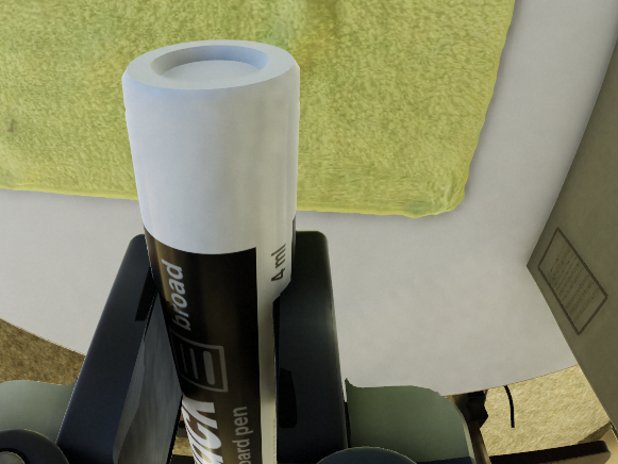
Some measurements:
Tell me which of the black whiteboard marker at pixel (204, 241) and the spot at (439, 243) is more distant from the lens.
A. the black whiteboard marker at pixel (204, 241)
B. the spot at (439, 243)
B. the spot at (439, 243)

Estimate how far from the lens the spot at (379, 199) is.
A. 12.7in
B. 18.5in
A. 12.7in

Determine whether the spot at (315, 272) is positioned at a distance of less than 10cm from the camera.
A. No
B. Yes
B. Yes

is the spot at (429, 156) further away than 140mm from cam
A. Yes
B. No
A. Yes

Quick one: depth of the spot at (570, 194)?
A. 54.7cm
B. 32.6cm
B. 32.6cm

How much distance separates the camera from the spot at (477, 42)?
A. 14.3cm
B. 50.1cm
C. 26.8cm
C. 26.8cm

